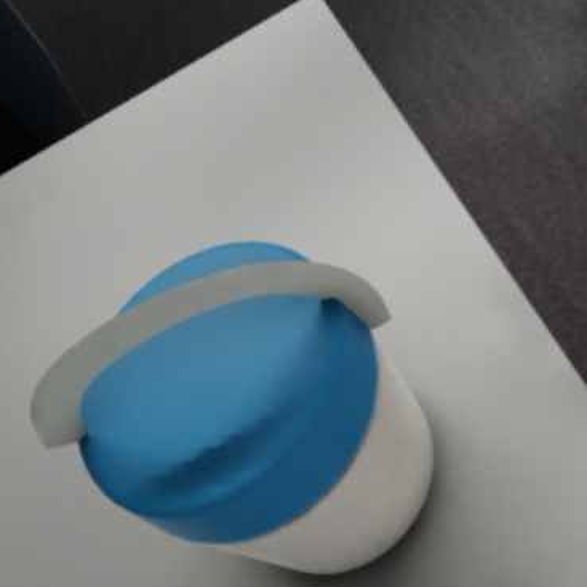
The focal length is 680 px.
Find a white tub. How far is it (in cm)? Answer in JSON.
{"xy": [253, 389], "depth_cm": 21.2}
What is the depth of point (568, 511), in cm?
27.3
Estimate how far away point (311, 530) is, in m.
0.23
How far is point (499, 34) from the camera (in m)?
1.58
